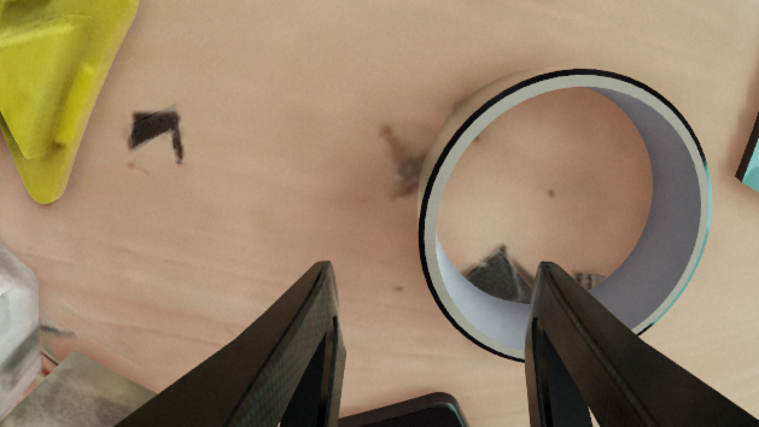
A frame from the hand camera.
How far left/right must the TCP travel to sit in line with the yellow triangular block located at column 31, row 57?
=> 12.9 cm to the left
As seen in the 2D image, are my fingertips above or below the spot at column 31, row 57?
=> below
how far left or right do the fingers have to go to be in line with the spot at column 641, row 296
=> 6.8 cm to the right
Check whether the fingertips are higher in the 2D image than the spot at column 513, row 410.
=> yes
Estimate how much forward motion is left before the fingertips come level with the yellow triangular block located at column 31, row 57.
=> 4.2 cm
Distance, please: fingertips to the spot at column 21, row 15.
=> 17.6 cm
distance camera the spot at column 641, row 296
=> 12.8 cm
